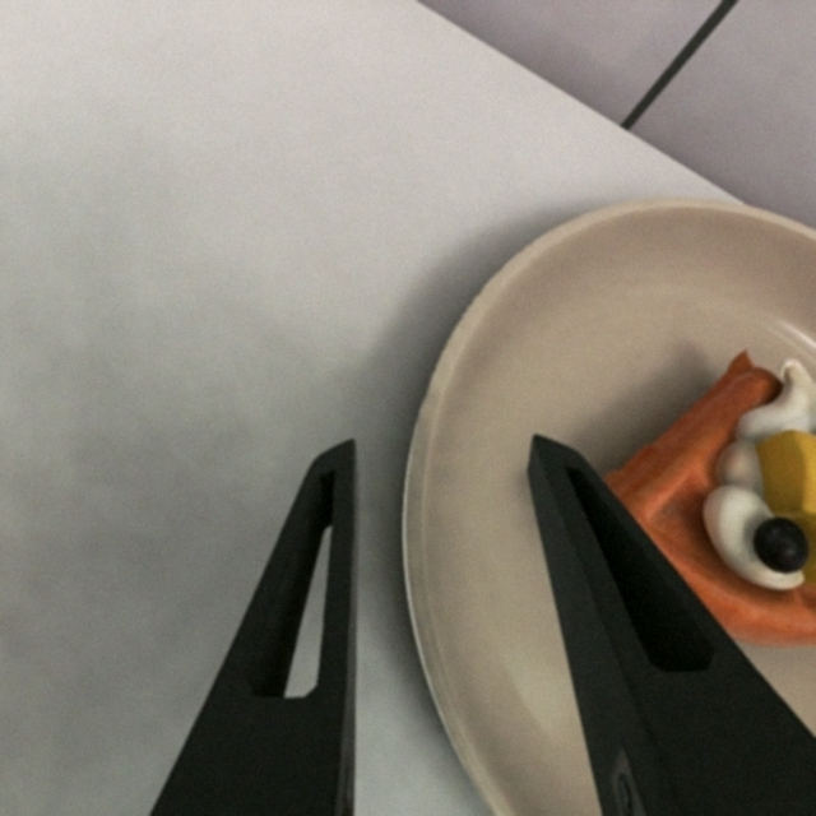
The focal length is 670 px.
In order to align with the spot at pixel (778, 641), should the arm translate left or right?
right
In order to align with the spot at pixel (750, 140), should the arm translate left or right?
right
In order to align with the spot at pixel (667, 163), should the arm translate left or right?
right
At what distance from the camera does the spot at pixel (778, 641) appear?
0.175 m
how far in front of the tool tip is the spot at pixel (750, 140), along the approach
0.161 m
